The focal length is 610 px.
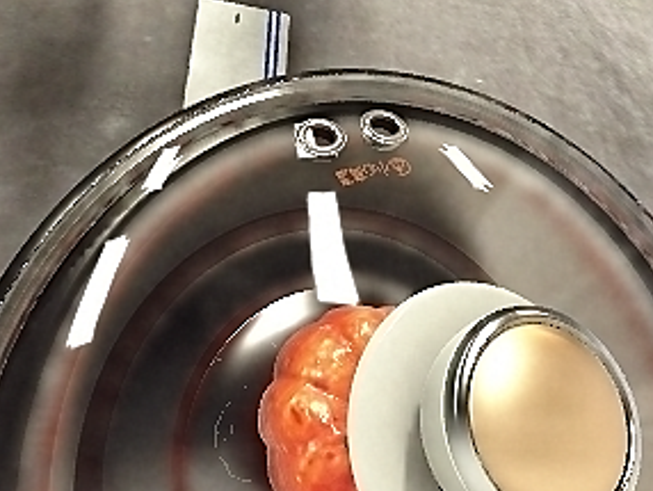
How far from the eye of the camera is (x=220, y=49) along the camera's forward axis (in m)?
0.353

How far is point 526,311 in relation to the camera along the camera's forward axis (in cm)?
13.0

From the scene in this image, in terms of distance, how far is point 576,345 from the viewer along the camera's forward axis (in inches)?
5.12

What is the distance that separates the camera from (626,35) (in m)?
0.467

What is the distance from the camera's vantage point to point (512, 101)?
407mm

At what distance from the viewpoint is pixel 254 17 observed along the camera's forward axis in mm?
368

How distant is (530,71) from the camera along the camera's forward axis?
16.62 inches
